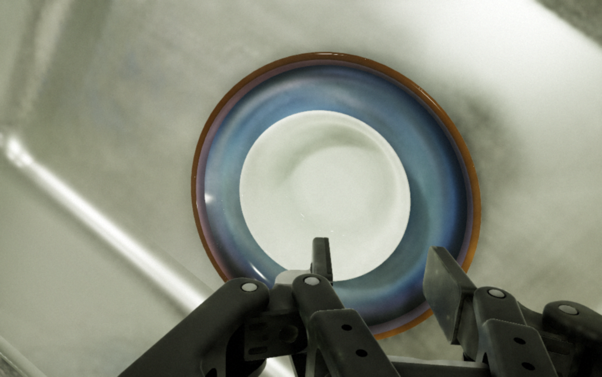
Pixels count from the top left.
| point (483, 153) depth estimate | 27.9 centimeters |
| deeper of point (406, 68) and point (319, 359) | point (406, 68) |
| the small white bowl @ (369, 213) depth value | 29.9 centimeters |
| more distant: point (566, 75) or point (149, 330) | point (149, 330) |
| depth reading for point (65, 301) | 31.0 centimeters |
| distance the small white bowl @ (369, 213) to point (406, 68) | 10.8 centimeters |
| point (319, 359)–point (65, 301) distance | 29.0 centimeters |
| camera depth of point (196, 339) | 9.1 centimeters |
